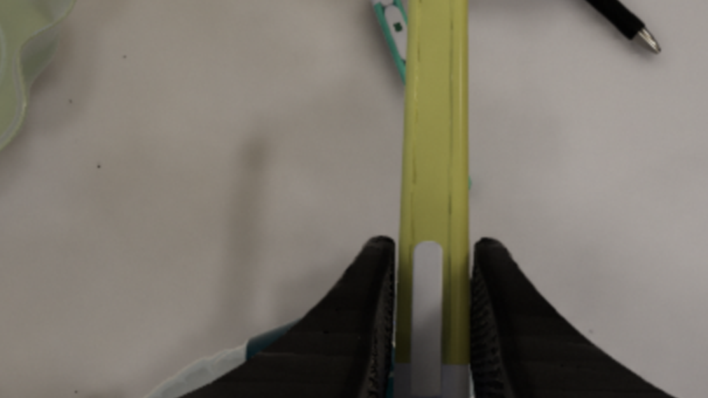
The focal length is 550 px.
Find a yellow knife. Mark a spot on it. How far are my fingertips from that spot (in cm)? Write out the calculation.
Where the fingertips would meet: at (432, 273), depth ~ 12.4 cm
Yellow knife: at (441, 60), depth ~ 12.7 cm
Forward = object depth - fingertip depth = 12.7 - 12.4 = 0.3 cm
Right of the fingertips ~ 0.2 cm
Down from the fingertips ~ -4.8 cm
Distance = sqrt(forward**2 + right**2 + down**2) = sqrt(0.3**2 + 0.2**2 + (-4.8)**2) = 4.8 cm
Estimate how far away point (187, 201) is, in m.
0.282
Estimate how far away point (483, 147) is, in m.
0.293
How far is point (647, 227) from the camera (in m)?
0.283
